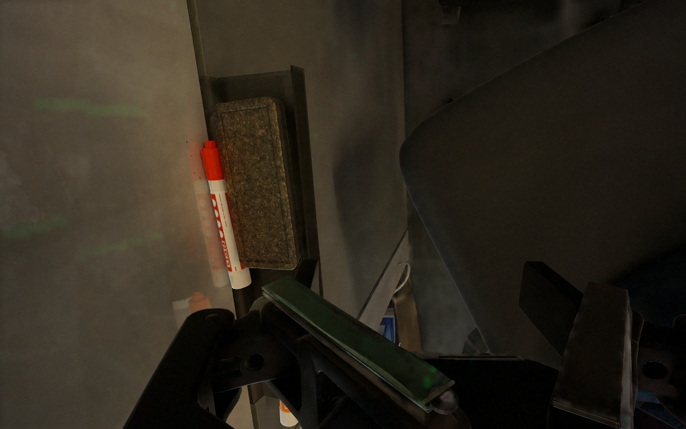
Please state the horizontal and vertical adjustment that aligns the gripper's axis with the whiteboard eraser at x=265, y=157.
90 millimeters left, then 37 millimeters up
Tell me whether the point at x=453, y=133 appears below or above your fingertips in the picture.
Above
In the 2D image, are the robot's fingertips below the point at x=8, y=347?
No
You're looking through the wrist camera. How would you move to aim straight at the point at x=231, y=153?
117 millimeters left, then 38 millimeters up
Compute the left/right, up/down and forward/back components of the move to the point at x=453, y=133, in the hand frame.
76 millimeters right, then 45 millimeters up, then 234 millimeters forward
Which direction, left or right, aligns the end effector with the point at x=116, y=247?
Left
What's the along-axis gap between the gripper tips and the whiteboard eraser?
About 105 millimeters
